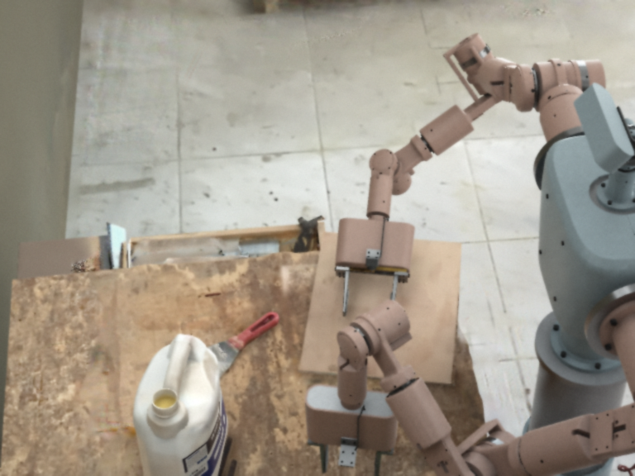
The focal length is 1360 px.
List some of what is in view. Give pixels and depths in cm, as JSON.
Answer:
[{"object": "red handled scraper", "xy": [222, 354], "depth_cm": 262.8}, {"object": "white jug", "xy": [178, 431], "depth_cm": 223.3}]

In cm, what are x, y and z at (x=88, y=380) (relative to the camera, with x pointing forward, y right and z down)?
(259.6, -43.7, 27.2)

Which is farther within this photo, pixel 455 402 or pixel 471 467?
pixel 455 402

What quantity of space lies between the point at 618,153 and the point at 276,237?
1.130 metres

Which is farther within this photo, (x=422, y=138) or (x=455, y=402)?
(x=422, y=138)

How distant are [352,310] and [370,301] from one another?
0.139 ft

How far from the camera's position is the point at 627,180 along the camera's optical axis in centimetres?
206.2

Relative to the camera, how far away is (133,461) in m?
2.465

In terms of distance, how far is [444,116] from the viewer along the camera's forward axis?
2.783 metres

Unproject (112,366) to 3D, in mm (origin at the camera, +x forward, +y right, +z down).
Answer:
(2620, -393, 247)

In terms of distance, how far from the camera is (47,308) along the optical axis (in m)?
2.725

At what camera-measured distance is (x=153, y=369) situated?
232.5cm

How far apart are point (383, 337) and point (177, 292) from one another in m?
0.775

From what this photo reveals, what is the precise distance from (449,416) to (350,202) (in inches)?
68.36

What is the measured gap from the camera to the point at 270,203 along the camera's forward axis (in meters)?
4.199

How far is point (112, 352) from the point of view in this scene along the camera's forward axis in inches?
104.09

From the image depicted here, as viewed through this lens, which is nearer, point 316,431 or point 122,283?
point 316,431

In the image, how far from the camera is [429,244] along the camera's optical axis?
2.824 m
